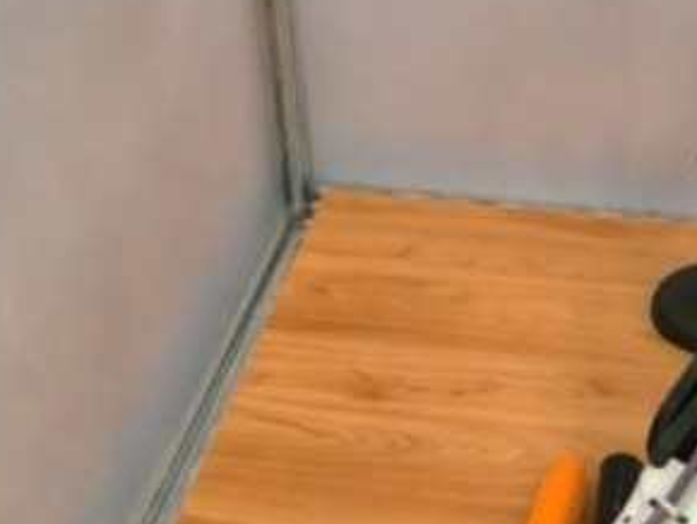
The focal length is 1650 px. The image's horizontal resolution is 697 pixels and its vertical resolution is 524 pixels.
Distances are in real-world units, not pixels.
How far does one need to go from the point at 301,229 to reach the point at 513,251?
211 mm

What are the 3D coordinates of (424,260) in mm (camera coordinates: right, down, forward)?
(67, -1, 1460)

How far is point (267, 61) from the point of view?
1506 millimetres

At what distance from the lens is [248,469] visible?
1253mm

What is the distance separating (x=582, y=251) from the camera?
145.9 cm

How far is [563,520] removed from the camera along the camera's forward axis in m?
1.144

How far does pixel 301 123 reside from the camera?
5.119 ft

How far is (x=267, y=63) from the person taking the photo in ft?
4.947

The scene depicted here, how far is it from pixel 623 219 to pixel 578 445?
0.311 meters

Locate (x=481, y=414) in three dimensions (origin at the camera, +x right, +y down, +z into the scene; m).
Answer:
(0.104, 0.120, 1.289)

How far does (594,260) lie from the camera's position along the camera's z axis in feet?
4.746

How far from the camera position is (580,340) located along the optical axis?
135.7 centimetres

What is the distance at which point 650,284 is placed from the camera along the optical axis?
141.4cm

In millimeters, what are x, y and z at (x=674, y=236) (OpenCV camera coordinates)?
(292, -23, 1470)

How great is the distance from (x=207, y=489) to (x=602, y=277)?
407 mm
